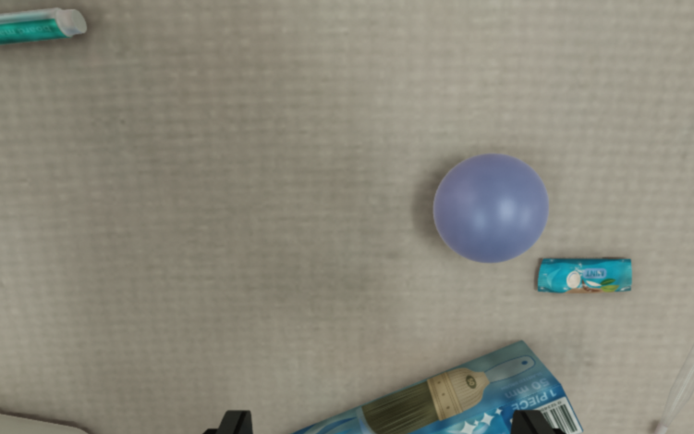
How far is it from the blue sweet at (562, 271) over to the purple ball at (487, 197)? About 10.6 centimeters
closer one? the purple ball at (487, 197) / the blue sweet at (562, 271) The purple ball
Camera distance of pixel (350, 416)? About 27.6 centimeters
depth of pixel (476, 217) About 19.7 centimeters
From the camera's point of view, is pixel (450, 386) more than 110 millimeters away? Yes
